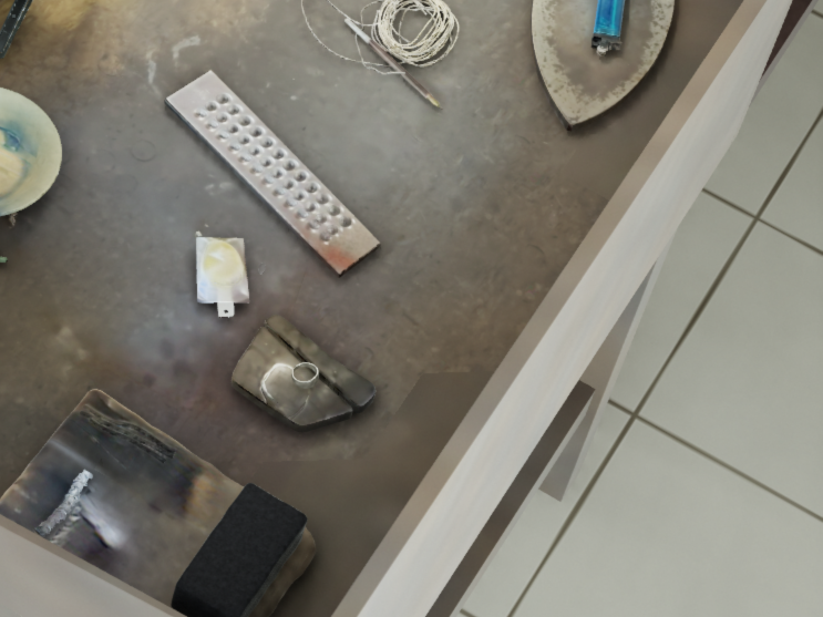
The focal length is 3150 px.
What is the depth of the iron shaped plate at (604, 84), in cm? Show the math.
True span ≈ 10.7 cm
Opposite edges: (529, 24), (657, 58)
Span in pixels = √((657 − 529)² + (58 − 24)²) = 132 px
Distance = focal length × true span / span in pixels = 3150 × 10.7 / 132 = 255.3 cm
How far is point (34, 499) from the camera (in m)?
2.208
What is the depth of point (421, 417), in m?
2.325
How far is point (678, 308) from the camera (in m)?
3.389
